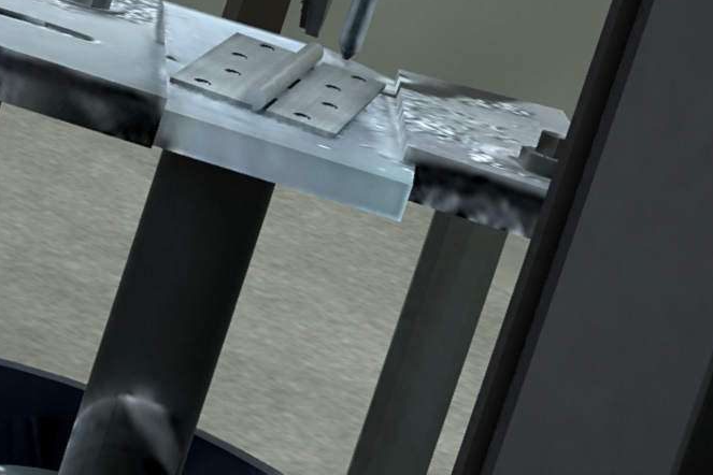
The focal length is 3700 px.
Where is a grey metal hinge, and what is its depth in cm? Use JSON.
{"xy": [330, 102], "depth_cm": 122.9}
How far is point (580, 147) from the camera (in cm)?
47.1
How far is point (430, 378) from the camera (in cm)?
131.3
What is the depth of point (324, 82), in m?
1.264
